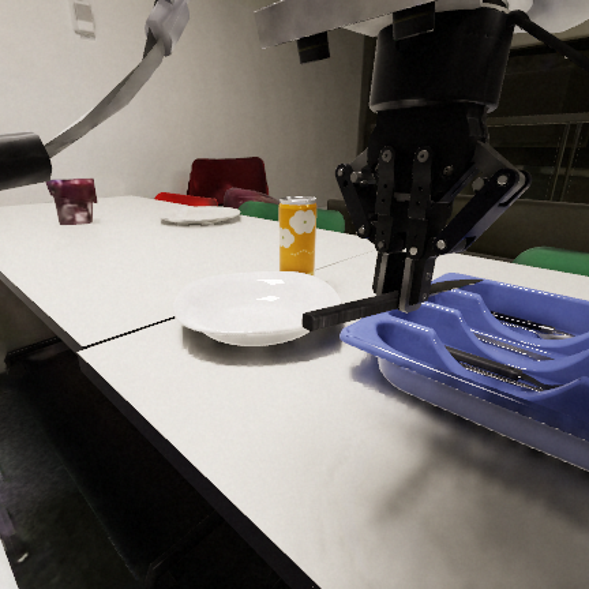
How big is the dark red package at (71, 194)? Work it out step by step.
True span ~ 13.7 cm
Edge pixels: (71, 178), (71, 224)
Span in the image = 224 - 178 = 46 px
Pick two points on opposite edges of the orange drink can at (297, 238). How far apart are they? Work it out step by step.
True span ~ 11.9 cm
Edge pixels: (297, 196), (297, 272)
Span in the image = 272 - 196 = 76 px
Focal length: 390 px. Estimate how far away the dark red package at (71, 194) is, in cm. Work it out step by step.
Depth = focal length * true span / span in the image = 390 * 13.7 / 46 = 116.2 cm
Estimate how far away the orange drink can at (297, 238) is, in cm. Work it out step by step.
Depth = focal length * true span / span in the image = 390 * 11.9 / 76 = 61.1 cm
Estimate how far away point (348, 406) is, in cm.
35.2
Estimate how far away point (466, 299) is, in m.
0.48
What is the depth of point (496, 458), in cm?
29.3
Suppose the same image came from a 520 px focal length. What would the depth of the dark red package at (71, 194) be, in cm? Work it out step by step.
Depth = focal length * true span / span in the image = 520 * 13.7 / 46 = 154.9 cm
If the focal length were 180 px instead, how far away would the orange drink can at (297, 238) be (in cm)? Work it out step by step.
Depth = focal length * true span / span in the image = 180 * 11.9 / 76 = 28.2 cm
